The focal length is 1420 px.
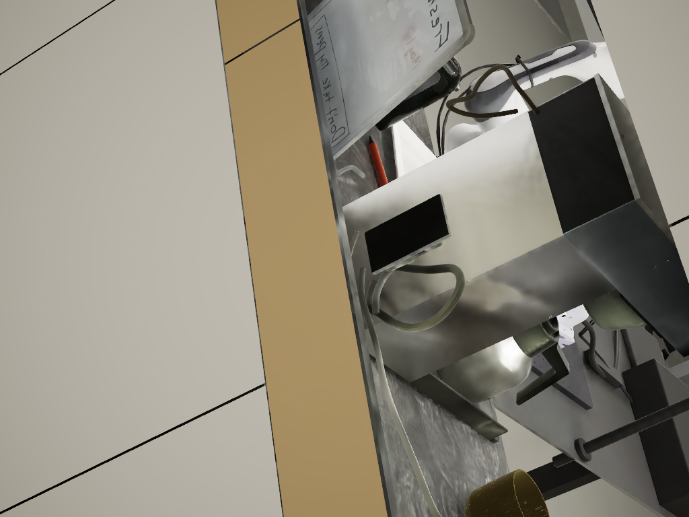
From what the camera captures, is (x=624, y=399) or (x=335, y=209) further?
(x=624, y=399)

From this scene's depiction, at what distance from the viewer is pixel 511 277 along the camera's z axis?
187.0 centimetres

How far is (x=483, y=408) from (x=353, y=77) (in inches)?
22.80

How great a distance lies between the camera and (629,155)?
1826mm

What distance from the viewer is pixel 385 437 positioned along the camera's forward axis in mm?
1925

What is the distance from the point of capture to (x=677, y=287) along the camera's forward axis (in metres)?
1.947

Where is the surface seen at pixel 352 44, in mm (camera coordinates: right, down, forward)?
(11, -308, 2053)

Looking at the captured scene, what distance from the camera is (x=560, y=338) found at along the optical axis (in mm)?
3007

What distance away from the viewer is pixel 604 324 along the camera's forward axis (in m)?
2.078

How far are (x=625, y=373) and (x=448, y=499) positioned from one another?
4.980 feet

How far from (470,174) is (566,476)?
190.3 cm

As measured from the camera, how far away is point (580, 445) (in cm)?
294.0

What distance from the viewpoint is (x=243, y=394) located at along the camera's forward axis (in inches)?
71.03

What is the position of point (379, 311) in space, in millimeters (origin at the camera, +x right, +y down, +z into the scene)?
(45, 67, 1804)

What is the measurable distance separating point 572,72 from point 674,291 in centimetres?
76.9

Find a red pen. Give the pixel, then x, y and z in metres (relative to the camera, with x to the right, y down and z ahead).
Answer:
(381, 172), at (0.060, -0.140, 2.321)

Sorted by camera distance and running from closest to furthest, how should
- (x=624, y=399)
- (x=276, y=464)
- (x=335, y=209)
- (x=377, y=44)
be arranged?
(x=276, y=464) → (x=335, y=209) → (x=377, y=44) → (x=624, y=399)

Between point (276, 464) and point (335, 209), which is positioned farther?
point (335, 209)
